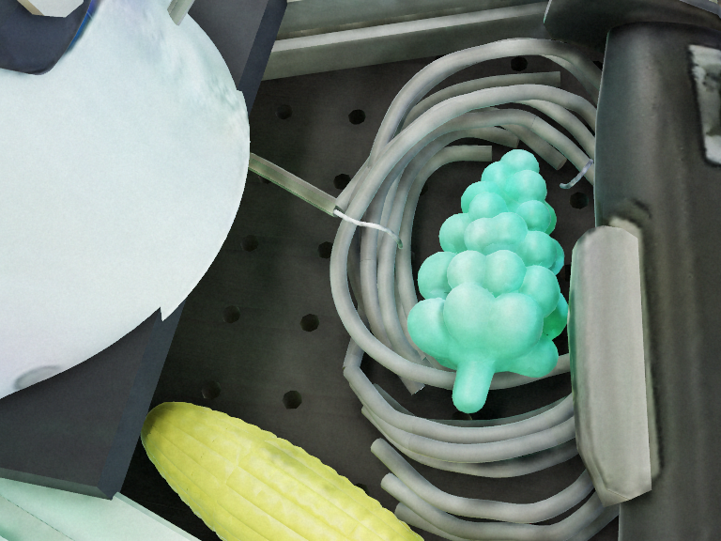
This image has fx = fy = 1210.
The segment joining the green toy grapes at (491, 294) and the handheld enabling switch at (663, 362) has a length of 0.05 metres.
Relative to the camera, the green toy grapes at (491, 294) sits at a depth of 0.33 metres.
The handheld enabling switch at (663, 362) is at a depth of 0.30 metres.
